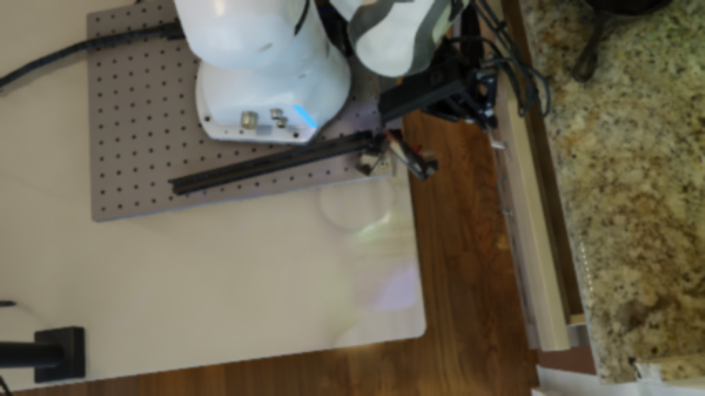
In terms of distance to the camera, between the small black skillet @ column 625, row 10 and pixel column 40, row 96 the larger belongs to pixel column 40, row 96.
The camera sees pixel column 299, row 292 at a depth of 87 centimeters.
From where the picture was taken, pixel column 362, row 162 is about 87 centimeters away.
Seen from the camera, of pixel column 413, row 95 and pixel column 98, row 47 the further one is pixel column 98, row 47.
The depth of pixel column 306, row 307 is 87 centimeters.
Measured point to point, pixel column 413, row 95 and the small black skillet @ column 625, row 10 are 31 centimeters apart.
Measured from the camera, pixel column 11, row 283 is 94 centimeters away.
